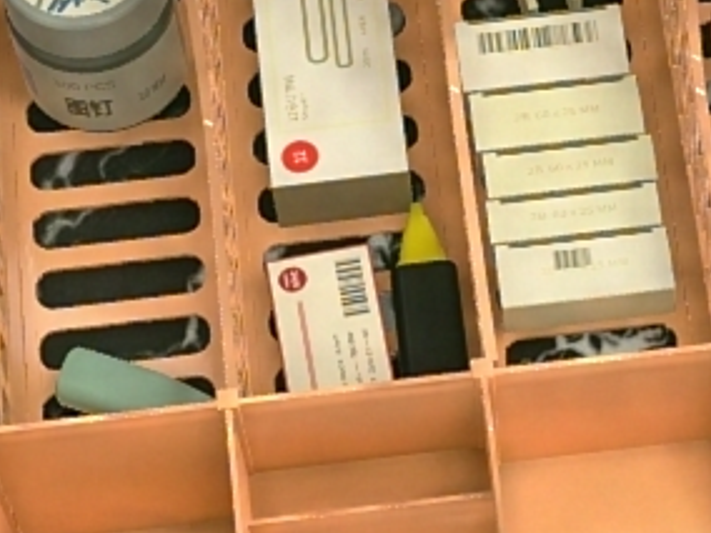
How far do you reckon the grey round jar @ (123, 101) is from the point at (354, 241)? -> 3.8 inches.
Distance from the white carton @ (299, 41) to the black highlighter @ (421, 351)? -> 4.9 inches.
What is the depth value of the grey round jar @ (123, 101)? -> 45.0 inches.
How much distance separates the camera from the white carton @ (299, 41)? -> 44.9 inches.
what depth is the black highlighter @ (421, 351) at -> 43.1 inches.
